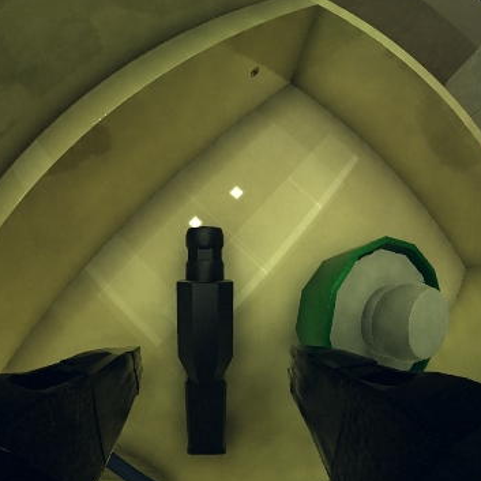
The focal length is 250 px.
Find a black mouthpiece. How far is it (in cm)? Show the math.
Position in the image: (202, 410)
Edge pixels: (177, 340), (233, 340)
Apparent size = 233 - 177 = 56 px
Physical size ≈ 2.0 cm
Distance = focal length × physical size / apparent size = 250 × 2.0 / 56 = 8.9 cm
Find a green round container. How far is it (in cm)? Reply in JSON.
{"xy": [335, 273], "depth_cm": 8.2}
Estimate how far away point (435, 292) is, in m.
0.058
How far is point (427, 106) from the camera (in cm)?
7.2
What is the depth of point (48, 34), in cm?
3.3
